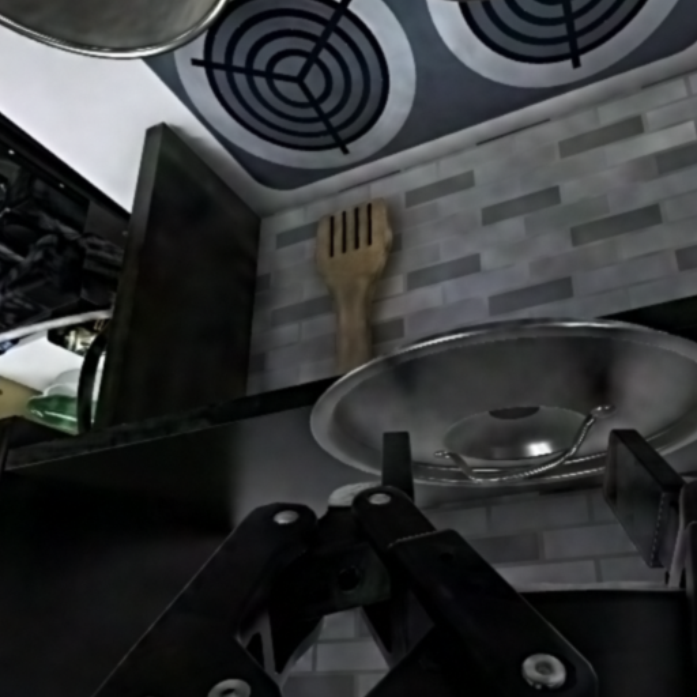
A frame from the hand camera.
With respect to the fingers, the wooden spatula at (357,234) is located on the left.
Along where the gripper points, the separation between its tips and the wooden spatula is 209 millimetres.
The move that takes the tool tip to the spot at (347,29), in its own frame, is 52 millimetres left, 139 millimetres up and 179 millimetres forward.
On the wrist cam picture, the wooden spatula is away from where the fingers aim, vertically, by 46 millimetres up.
